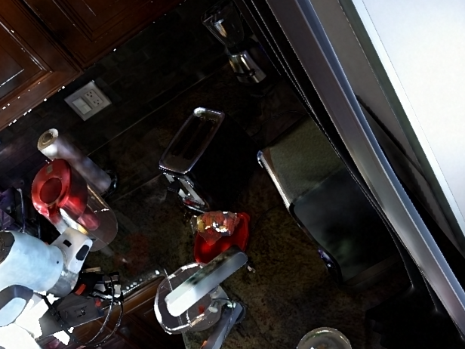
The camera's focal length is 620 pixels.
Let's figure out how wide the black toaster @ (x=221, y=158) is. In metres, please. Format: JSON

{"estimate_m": 0.24}

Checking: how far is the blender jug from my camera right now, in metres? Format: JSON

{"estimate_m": 1.81}

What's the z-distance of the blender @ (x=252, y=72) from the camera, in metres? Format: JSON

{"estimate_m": 1.92}

